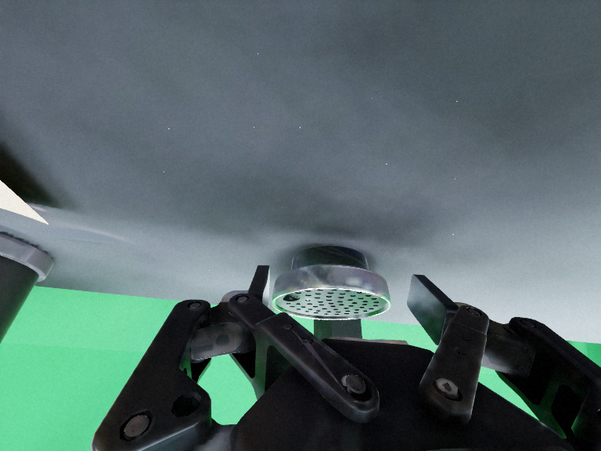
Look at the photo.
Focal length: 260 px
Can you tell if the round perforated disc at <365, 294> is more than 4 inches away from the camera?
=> Yes.
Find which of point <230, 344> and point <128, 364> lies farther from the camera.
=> Point <128, 364>.
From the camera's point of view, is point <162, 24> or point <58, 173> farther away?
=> Point <58, 173>.
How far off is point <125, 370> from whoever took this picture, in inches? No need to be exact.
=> 15 inches.
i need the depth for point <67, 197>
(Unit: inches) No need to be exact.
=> 6 inches.
